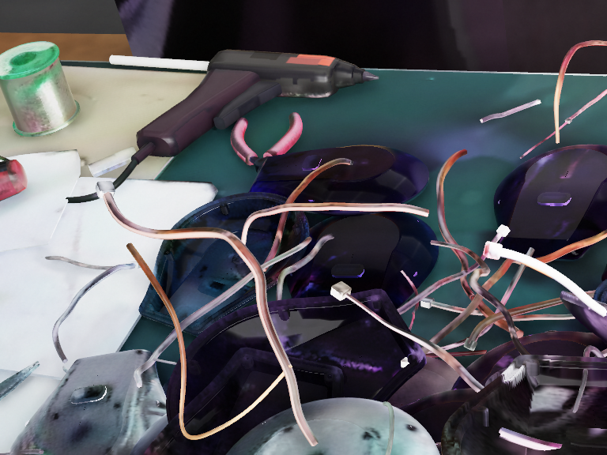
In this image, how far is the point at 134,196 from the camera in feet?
2.626

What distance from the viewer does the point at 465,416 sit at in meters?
0.358

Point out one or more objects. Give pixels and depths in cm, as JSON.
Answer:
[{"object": "pale rounded shell", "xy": [324, 433], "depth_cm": 45.1}, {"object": "solder wire spool", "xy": [29, 90], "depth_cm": 88.4}, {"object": "dark oval shell", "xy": [586, 313], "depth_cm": 45.7}, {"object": "pink handled pliers", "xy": [288, 139], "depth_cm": 81.3}]

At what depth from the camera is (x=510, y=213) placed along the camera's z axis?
2.241ft

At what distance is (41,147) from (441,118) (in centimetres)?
31.9

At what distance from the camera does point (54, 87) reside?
895 millimetres

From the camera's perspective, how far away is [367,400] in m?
0.472

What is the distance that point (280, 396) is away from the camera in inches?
19.81

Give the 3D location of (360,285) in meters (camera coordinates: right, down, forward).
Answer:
(0.033, 0.034, 0.658)

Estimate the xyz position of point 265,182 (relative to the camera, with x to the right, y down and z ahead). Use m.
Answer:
(-0.025, -0.030, 0.743)

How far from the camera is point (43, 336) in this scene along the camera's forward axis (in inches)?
27.30

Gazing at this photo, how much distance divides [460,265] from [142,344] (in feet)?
0.646

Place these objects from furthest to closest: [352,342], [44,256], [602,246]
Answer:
[44,256], [602,246], [352,342]

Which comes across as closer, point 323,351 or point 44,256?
point 323,351

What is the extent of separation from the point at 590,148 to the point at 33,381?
1.223 feet

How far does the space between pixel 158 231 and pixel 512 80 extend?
432mm

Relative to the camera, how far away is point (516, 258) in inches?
16.65

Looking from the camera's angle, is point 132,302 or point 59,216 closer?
point 132,302
